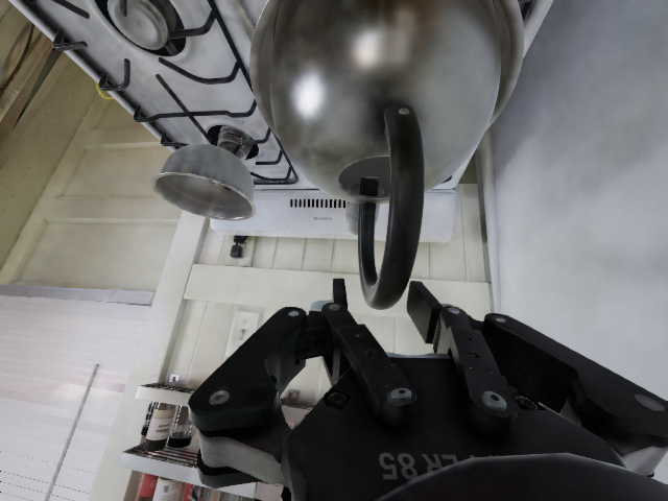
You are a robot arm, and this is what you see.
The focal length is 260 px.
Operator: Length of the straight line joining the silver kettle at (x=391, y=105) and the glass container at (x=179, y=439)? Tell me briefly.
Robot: approx 27.6 in
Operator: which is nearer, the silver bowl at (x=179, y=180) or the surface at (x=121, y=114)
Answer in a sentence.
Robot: The silver bowl at (x=179, y=180) is closer to the camera.
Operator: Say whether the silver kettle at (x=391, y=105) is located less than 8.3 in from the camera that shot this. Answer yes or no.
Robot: Yes
